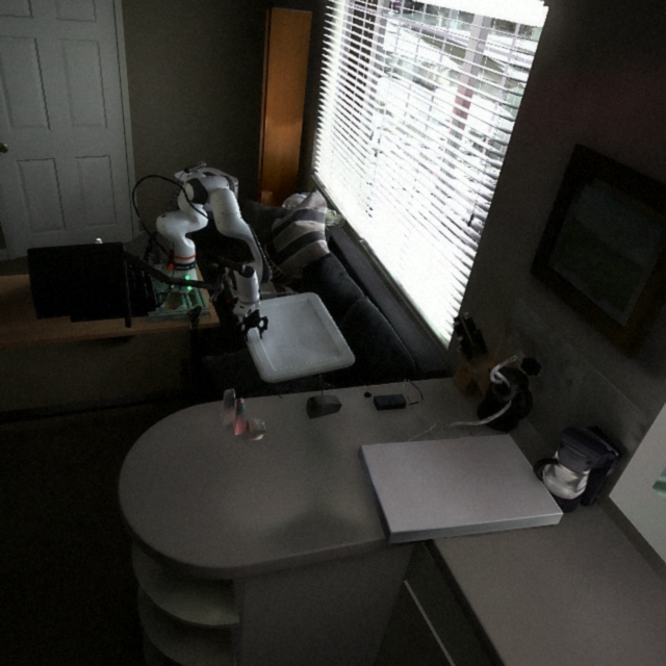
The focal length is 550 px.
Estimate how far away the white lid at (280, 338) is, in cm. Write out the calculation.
Actual size ≈ 41.7 cm
Edge pixels: (247, 346), (337, 326)
Apparent size = √((337 - 247)² + (346 - 326)²) = 92 px
Depth = focal length × actual size / apparent size = 550 × 41.7 / 92 = 249.3 cm
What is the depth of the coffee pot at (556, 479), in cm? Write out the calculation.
Actual size ≈ 15.7 cm
Edge pixels: (536, 462), (584, 488)
Apparent size = √((584 - 536)² + (488 - 462)²) = 55 px
Depth = focal length × actual size / apparent size = 550 × 15.7 / 55 = 157.0 cm
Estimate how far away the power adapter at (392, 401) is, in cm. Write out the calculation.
Actual size ≈ 11.6 cm
Edge pixels: (373, 403), (405, 401)
Apparent size = √((405 - 373)² + (403 - 401)²) = 32 px
Depth = focal length × actual size / apparent size = 550 × 11.6 / 32 = 199.4 cm
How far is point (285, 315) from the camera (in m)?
2.615
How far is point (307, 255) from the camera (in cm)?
320.6
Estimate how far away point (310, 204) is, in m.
3.218
